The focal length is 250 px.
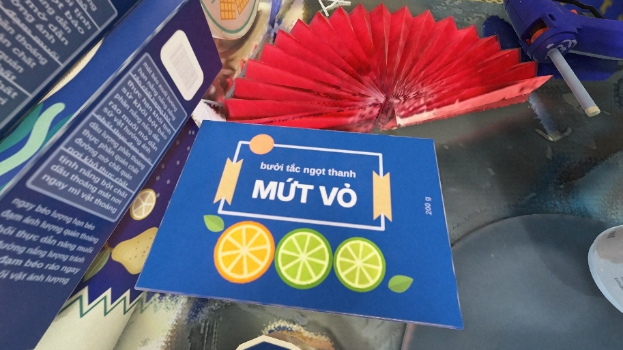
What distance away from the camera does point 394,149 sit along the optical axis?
14.1 cm

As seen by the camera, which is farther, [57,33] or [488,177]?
[488,177]

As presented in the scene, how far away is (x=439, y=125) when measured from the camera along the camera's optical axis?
212mm

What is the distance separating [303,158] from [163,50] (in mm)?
82

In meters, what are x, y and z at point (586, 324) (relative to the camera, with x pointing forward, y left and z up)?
(0.142, -0.157, -0.085)

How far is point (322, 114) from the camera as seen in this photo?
196 millimetres

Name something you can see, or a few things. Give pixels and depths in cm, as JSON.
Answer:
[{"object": "red paper fan", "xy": [407, 61], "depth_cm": 22.5}, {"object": "blue glue gun", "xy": [543, 24], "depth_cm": 24.1}, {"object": "blue box", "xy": [245, 200], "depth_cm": 12.6}, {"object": "black power cord", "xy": [580, 4], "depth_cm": 29.4}]

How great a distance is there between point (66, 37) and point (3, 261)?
0.244 ft

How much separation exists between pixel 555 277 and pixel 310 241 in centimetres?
15.9

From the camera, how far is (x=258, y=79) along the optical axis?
22.4 cm

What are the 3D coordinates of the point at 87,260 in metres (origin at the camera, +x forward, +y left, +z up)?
(0.098, 0.089, -0.034)

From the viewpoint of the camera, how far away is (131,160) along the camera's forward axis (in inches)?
4.16

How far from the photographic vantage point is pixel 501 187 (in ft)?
0.61

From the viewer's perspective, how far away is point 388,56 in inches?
9.60

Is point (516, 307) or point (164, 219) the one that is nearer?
point (164, 219)

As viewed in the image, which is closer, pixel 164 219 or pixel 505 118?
pixel 164 219

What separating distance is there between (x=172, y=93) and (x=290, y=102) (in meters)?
0.10

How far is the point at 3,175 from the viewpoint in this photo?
70 millimetres
